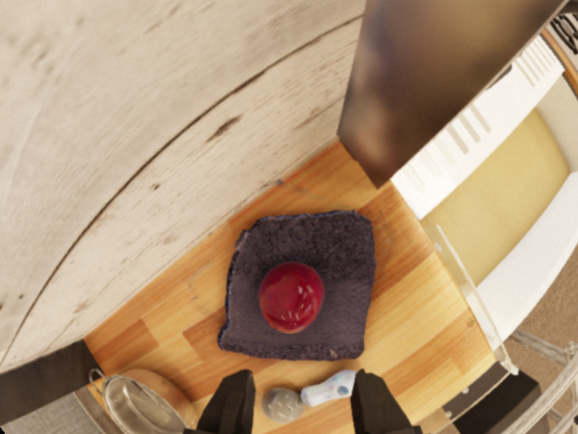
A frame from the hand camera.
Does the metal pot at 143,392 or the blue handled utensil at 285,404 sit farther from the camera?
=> metal pot
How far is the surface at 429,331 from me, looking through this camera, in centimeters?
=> 16.6
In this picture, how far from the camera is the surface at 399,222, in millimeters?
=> 171
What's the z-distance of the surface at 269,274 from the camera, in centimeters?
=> 15.3
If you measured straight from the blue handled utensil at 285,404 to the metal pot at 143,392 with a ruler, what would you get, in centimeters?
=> 14.7
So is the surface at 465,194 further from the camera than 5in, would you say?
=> Yes
